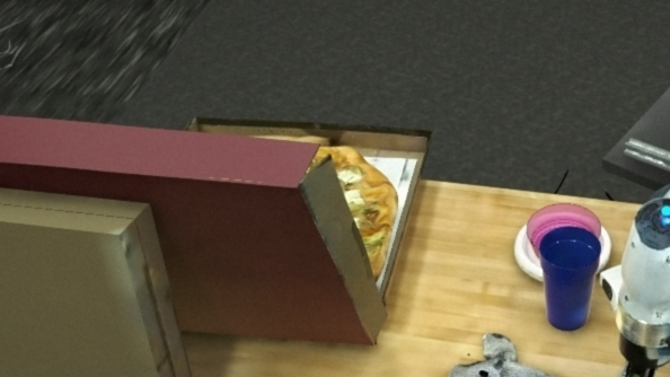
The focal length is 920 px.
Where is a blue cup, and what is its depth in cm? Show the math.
Location: (572, 281)
Edges: (570, 225), (570, 330)
Size in the image = 330 − 225 = 105 px
Physical size ≈ 16.3 cm
Distance = focal length × physical size / size in the image = 920 × 16.3 / 105 = 142.8 cm
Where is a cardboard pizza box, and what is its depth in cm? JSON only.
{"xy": [256, 210], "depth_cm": 105.7}
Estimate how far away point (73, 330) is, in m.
1.128
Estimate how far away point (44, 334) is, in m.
1.145
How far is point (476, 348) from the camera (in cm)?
138.6
